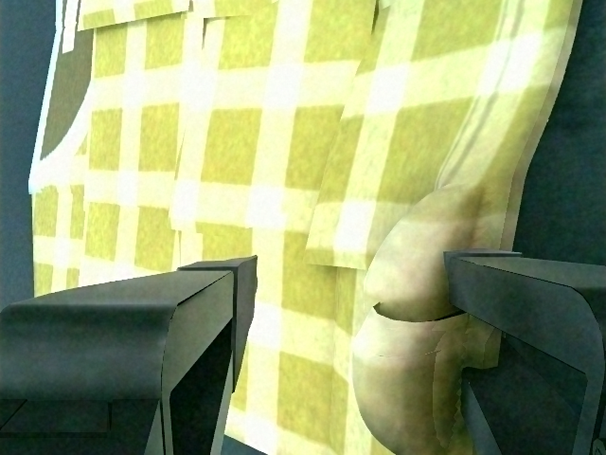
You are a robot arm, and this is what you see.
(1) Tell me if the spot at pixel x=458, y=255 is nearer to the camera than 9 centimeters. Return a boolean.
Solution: false
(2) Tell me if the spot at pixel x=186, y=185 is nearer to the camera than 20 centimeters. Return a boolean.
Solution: false
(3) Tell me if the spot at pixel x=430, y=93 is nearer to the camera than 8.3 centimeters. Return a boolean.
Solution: false
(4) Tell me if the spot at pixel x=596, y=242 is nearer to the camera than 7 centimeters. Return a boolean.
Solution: false
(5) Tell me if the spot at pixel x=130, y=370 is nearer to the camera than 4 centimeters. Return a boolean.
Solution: false
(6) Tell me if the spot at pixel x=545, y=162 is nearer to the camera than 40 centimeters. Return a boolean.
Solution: true
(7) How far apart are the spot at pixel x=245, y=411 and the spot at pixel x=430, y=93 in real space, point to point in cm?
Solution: 12.4
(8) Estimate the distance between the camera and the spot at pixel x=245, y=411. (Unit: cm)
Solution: 22.4
